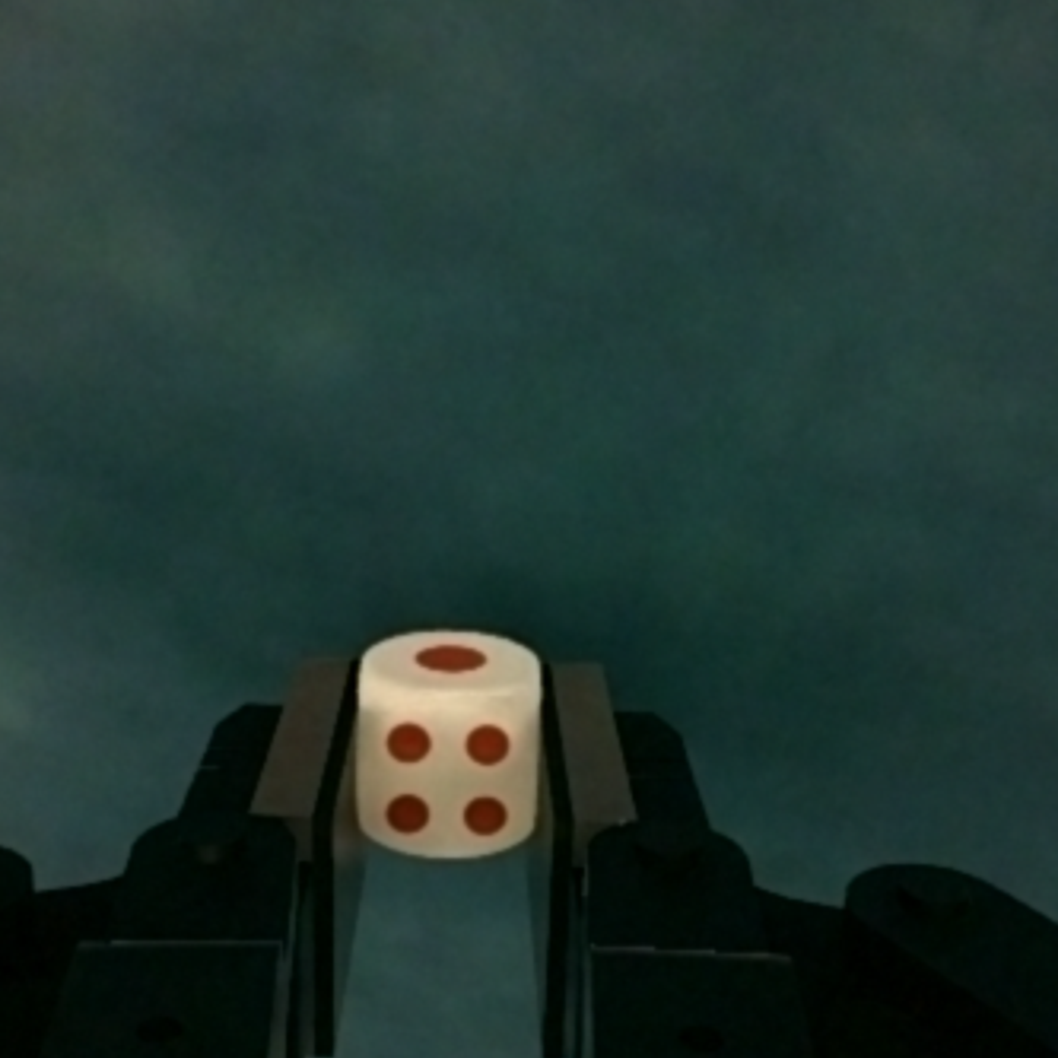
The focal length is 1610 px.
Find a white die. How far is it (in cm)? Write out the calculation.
Location: (440, 741)
Edge pixels: (447, 632), (447, 857)
Size in pixels = 857 - 632 = 225 px
Physical size ~ 2.2 cm
Distance = focal length * physical size / size in pixels = 1610 * 2.2 / 225 = 15.7 cm
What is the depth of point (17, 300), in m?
0.173
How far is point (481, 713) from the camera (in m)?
0.144
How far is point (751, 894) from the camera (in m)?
0.113
